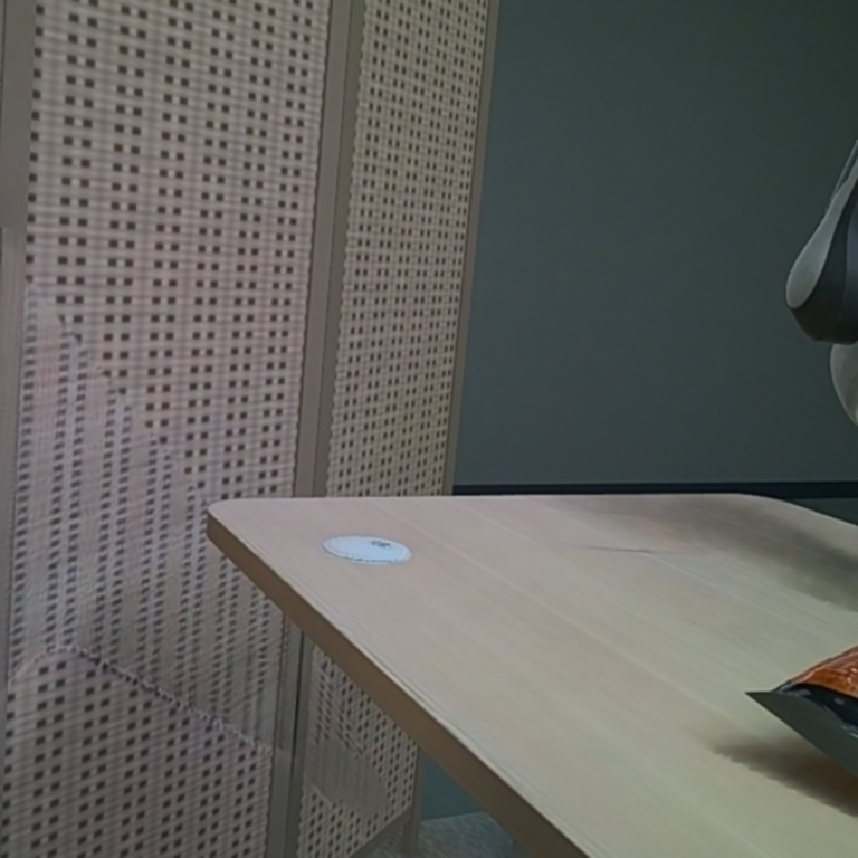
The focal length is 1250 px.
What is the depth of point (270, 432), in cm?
151.1
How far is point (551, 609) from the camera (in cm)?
93.8
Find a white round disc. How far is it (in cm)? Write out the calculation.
Pixel: (366, 547)
Opposite edges: (323, 546), (409, 552)
Apparent size = √((409 - 323)² + (552 - 546)²) = 86 px
True size ≈ 7.3 cm
Distance = focal length · true size / apparent size = 1250 · 7.3 / 86 = 106.1 cm
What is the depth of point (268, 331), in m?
1.48
